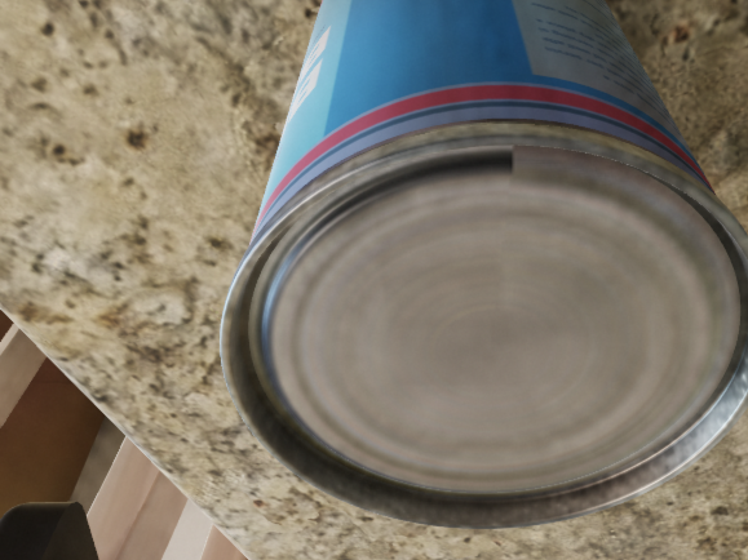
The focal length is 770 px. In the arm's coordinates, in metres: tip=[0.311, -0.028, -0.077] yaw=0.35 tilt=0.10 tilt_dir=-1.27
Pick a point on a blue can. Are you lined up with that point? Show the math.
Blue can: pixel (467, 253)
Where the gripper would land: (503, 336)
Gap right in the image ≈ -0.007 m
Gap up in the image ≈ 0.014 m
Image right, in the arm's axes = (cos(yaw), sin(yaw)) = (cos(0.35), sin(0.35)) = (0.939, 0.343)
Image up, in the arm's axes = (-sin(yaw), cos(yaw)) = (-0.343, 0.939)
Move = gap right × image right + gap up × image up = -0.007 × (0.939, 0.343) + 0.014 × (-0.343, 0.939) = (-0.011, 0.011) m
Goal = tip + move = (0.311, -0.028) + (-0.011, 0.011) = (0.300, -0.017) m
Distance to move = √((-0.011)² + 0.011²) = 0.016 m
Lined up (within 0.02 m)? 0.016 < 0.02, so yes
